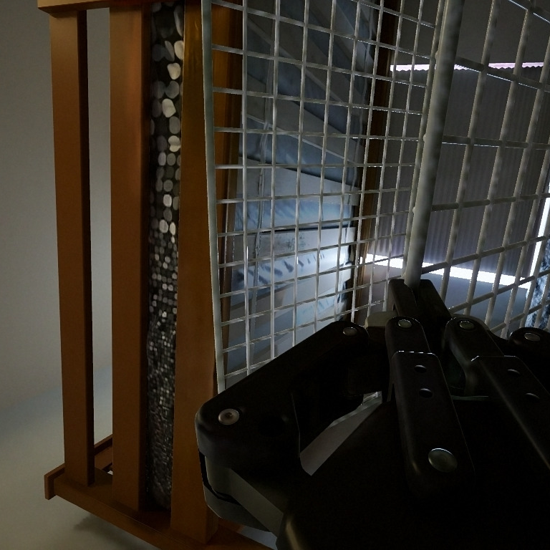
Question: Identify whether the white stand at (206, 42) is left or right of the gripper in the image.
Answer: left

Question: What is the remaining forward travel for the fingers to reach the white stand, in mm?
Answer: 143 millimetres

Question: up/down in my cam frame to face the white stand
Answer: up

